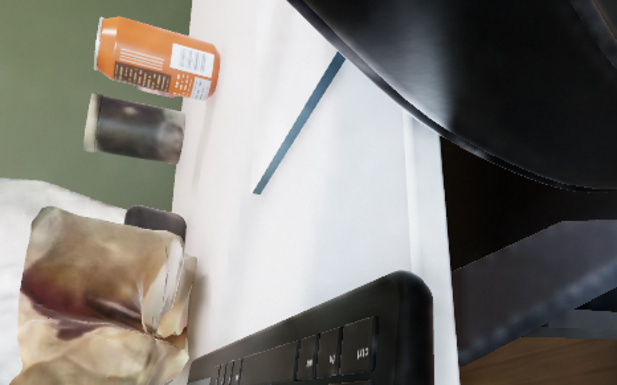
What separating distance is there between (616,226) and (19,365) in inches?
29.45

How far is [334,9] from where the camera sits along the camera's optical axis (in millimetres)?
139

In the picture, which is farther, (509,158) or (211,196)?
(211,196)

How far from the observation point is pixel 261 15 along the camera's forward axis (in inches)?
17.70

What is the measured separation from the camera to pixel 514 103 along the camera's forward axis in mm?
173

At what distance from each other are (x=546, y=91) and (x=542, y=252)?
0.385 feet

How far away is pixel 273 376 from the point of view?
0.242 metres

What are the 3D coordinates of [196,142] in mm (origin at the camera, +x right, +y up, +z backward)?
(-138, 61, -778)

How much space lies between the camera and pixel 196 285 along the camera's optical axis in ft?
1.975

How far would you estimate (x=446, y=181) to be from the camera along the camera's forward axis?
637 millimetres

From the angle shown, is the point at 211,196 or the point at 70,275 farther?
the point at 211,196

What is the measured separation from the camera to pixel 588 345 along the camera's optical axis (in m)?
0.945

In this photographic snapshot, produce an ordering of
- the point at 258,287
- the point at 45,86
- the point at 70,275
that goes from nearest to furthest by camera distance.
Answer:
1. the point at 258,287
2. the point at 70,275
3. the point at 45,86

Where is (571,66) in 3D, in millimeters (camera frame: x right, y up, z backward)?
(77, 37, -156)

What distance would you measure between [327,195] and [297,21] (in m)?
0.128

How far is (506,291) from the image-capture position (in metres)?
0.278

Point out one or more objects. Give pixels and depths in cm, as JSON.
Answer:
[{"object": "dark tin", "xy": [103, 122], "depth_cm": 90.8}, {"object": "brown hollow container", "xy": [118, 367], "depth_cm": 43.4}, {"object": "drink can", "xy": [115, 40], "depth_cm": 62.6}]

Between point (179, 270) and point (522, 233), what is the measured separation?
30.6 cm
